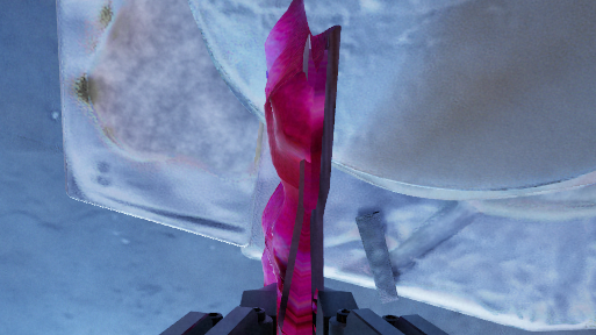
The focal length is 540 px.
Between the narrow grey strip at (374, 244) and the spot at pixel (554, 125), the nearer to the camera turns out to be the spot at pixel (554, 125).
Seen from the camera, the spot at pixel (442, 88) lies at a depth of 357 mm.
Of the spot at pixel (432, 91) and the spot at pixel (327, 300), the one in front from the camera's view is the spot at pixel (327, 300).
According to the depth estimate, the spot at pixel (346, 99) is 365 mm from the camera.
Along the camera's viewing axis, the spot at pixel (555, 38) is 336 mm out.
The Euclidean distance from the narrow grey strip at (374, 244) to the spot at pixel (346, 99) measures 140 mm.
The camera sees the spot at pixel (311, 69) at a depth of 159 mm.
